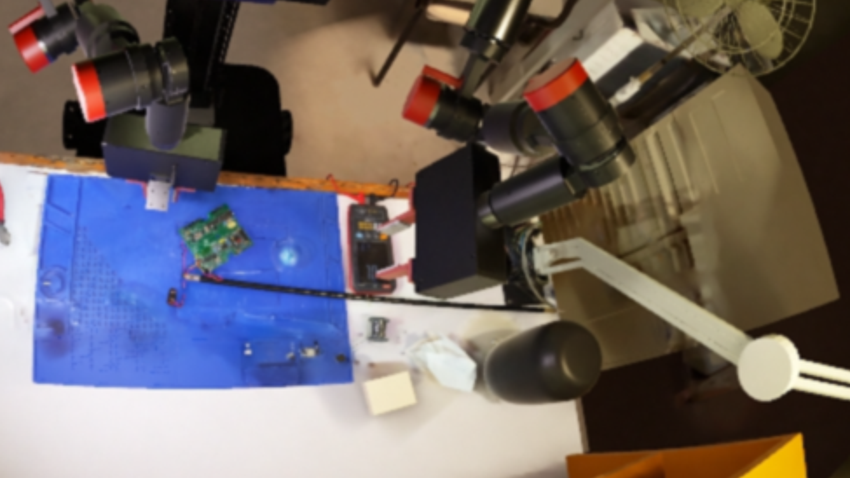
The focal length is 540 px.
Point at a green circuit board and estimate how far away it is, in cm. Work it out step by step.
Pixel: (220, 246)
Edge pixels: (204, 219), (228, 258)
Size in the image = √((228 - 204)² + (258 - 219)²) = 46 px
Physical size ≈ 6.6 cm
Depth = focal length × physical size / size in the image = 540 × 6.6 / 46 = 77.5 cm
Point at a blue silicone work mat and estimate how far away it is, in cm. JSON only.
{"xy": [103, 283], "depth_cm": 64.6}
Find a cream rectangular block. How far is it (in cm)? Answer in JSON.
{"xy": [383, 400], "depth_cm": 72.4}
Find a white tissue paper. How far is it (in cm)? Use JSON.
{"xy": [440, 351], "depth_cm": 78.7}
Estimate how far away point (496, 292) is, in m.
0.897
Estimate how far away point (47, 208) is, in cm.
64.9
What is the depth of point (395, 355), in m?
0.778
